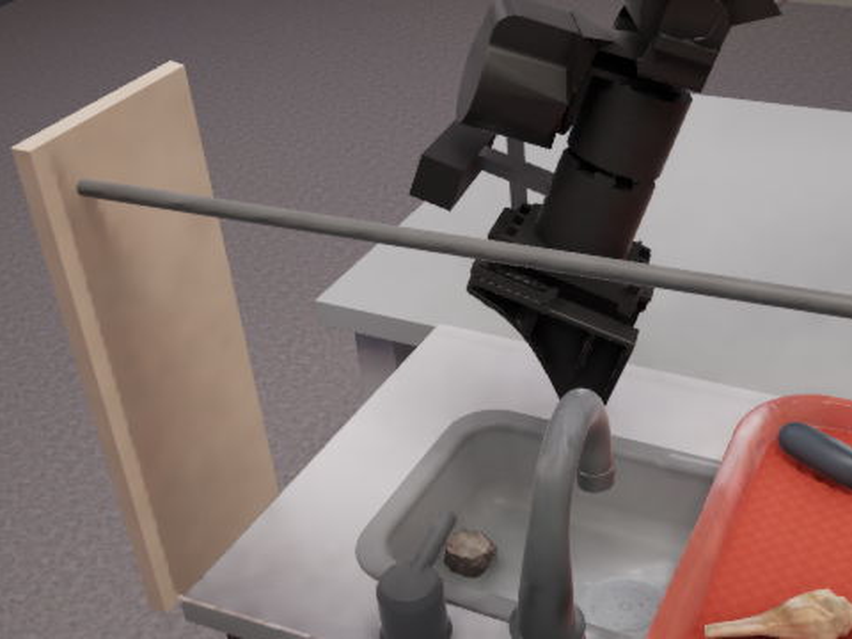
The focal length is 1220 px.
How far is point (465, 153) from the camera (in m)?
0.690
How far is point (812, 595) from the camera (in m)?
0.655
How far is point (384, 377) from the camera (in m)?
1.065
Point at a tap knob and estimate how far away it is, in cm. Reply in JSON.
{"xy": [421, 616], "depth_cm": 66.5}
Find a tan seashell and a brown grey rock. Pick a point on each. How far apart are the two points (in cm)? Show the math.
Tan seashell: pixel (794, 620), depth: about 64.8 cm
Brown grey rock: pixel (474, 558), depth: about 80.1 cm
Gap in the image plane: about 17.3 cm
Depth gap = 80.1 - 64.8 = 15.3 cm
Distance = sqrt(gap in the image plane^2 + depth gap^2) = sqrt(17.3^2 + 15.3^2) = 23.1 cm
